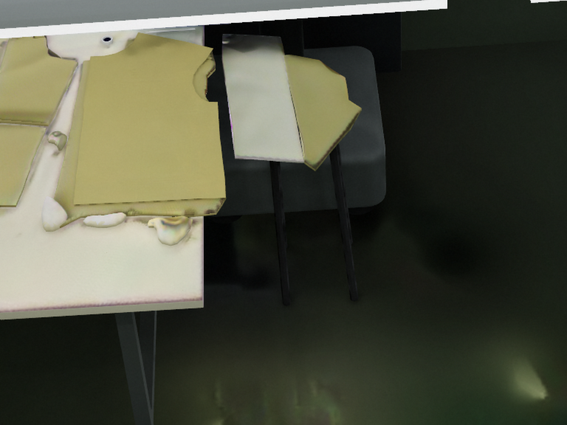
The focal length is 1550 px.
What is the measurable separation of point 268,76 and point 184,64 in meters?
0.246

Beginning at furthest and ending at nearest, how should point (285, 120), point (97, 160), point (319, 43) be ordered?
point (319, 43), point (285, 120), point (97, 160)

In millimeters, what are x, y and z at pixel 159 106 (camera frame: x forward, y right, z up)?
(4029, -324, 276)

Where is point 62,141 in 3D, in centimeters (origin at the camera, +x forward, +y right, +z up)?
(395.1, -56.5, 18.2)

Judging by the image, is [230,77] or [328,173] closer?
[230,77]

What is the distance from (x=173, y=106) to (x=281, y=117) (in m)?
0.309

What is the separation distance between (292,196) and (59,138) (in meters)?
0.966

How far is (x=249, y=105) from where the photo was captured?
416.8 centimetres

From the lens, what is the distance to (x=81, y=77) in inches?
163.40

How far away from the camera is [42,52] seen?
422.5 cm

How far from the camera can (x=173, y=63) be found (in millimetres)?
4163

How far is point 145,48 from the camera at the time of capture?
13.841ft

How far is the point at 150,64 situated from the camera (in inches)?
163.92

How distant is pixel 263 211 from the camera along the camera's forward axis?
4736 millimetres

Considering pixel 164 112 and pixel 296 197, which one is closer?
pixel 164 112

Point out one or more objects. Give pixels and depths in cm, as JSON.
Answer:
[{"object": "white flat panel", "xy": [252, 82], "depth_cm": 423.3}, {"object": "large tan sheet", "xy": [159, 142], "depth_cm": 392.3}]

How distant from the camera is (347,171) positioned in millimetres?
4638

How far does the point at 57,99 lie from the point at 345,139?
98.9 cm
